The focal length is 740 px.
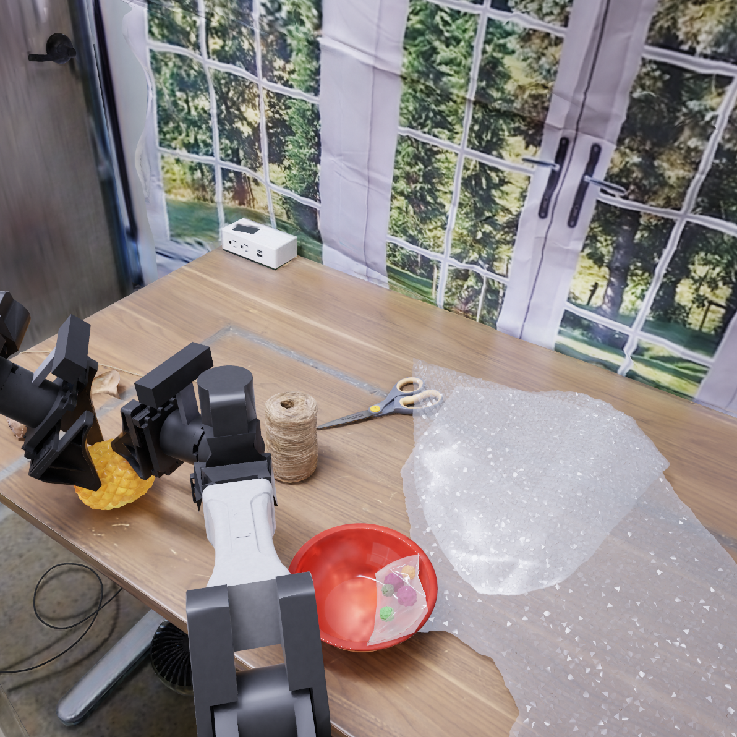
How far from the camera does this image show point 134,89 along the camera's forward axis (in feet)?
8.103

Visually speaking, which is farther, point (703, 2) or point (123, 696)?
point (123, 696)

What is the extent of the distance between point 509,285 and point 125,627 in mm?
1243

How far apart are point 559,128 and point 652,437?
468mm

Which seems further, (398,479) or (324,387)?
(324,387)

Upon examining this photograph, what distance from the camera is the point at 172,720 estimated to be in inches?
62.76

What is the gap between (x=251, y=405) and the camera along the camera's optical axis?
2.528 ft

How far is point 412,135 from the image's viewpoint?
1171 mm

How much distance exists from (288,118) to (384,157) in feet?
0.665

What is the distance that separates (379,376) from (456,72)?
0.469 meters

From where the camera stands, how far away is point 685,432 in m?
1.103

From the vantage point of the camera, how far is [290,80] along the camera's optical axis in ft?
4.085

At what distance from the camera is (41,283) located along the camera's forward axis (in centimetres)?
254.1

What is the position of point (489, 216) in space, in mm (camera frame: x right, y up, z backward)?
(194, 242, -1176)

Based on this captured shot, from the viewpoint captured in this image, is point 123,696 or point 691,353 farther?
point 123,696

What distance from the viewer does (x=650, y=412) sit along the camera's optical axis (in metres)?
1.136

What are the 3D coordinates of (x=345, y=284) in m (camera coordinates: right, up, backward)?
(-0.044, 0.161, -1.405)
